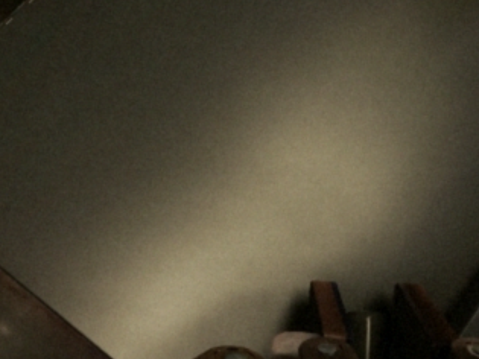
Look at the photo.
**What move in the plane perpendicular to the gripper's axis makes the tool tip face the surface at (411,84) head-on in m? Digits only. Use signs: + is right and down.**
[0.020, -0.060]

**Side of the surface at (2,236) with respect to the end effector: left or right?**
left

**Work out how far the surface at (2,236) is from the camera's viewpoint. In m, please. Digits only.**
0.169

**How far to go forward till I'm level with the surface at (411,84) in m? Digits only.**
0.042

